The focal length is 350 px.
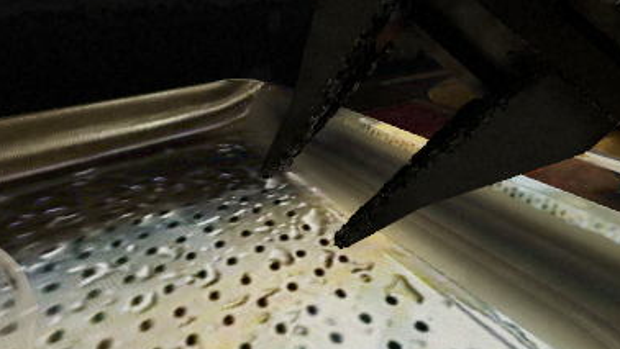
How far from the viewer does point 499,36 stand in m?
0.090

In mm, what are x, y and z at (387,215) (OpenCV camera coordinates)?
(24, 13, 111)

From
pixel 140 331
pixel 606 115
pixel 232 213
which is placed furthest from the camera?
pixel 232 213

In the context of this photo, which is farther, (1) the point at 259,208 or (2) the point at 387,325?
(1) the point at 259,208

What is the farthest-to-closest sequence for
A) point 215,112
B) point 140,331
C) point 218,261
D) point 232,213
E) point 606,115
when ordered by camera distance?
point 215,112
point 232,213
point 218,261
point 140,331
point 606,115

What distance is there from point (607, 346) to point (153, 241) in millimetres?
203

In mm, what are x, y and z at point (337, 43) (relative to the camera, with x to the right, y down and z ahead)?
(7, -36, 98)

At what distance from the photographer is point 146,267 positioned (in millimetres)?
167

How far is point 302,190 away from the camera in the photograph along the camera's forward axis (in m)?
0.230

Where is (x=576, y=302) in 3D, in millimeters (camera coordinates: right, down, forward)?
(108, 53, 145)

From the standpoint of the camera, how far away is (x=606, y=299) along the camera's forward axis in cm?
13.9

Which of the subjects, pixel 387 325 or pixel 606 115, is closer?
pixel 606 115

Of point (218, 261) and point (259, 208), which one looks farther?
point (259, 208)

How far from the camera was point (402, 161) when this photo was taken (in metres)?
0.200

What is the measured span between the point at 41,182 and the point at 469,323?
0.906 ft

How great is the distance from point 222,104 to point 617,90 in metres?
0.274

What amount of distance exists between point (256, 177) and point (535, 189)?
163mm

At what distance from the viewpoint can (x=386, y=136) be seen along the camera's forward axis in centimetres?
20.2

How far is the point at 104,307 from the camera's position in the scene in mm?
146

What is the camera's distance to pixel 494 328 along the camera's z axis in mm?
137

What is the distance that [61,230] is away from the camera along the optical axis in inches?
7.61

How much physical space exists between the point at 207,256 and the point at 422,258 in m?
0.107
